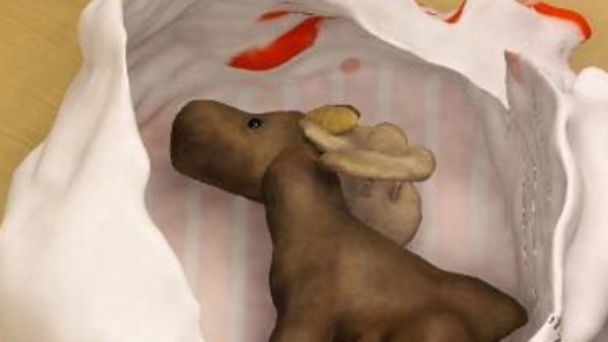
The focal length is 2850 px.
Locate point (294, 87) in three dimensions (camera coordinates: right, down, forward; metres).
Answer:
(-0.004, -0.040, 1.360)

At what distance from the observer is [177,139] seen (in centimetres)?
128.0

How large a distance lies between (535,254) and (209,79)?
20.9 centimetres

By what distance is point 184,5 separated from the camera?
1.263 m

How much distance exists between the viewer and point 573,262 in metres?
1.143

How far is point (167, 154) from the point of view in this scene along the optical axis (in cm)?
133.8

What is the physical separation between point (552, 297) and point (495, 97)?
206 millimetres

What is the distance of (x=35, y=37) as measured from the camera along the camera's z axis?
4.498ft

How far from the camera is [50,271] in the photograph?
114.2cm

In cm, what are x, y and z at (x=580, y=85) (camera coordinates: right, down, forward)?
(11.2, -3.5, 115.6)

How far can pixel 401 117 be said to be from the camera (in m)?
1.354

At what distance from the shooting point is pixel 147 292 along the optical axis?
1136 millimetres

